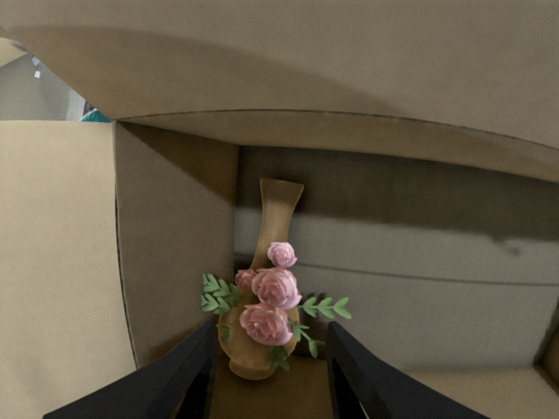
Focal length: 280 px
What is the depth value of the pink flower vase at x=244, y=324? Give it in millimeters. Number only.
131

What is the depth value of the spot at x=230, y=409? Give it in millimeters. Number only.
123

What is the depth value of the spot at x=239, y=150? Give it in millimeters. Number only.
170

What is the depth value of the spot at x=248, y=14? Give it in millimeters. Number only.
35

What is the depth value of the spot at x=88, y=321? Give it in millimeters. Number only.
74

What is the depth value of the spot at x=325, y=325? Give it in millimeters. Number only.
170

